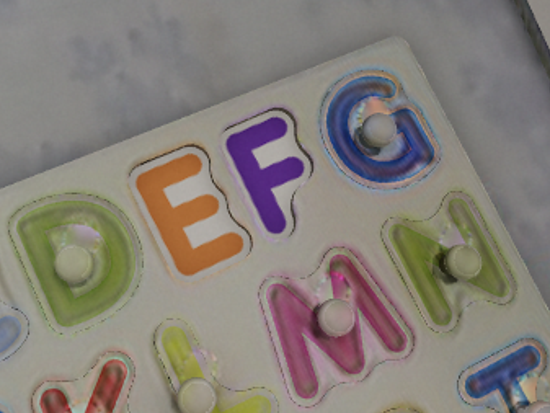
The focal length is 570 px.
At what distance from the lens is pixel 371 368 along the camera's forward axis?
0.20 m

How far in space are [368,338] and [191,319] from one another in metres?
0.06

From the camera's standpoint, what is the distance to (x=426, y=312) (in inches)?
8.32

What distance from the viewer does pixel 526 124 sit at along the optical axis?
24.8 centimetres

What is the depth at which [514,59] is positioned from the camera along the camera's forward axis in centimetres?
25.4

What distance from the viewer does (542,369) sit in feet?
0.71

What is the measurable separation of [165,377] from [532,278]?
5.71 inches

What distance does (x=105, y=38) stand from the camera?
0.21m

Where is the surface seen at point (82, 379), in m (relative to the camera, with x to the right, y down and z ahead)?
(-0.062, 0.056, 0.174)

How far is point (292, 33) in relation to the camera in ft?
0.76

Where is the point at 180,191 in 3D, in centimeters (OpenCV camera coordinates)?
(-3.4, -0.5, 20.0)

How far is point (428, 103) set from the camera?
23.1 centimetres

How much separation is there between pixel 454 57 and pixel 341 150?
6.9 centimetres

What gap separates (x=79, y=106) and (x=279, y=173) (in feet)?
0.26

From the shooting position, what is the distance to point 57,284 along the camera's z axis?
0.18 metres

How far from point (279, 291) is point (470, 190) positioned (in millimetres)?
84

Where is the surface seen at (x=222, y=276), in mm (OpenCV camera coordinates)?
(-19, 24, 195)
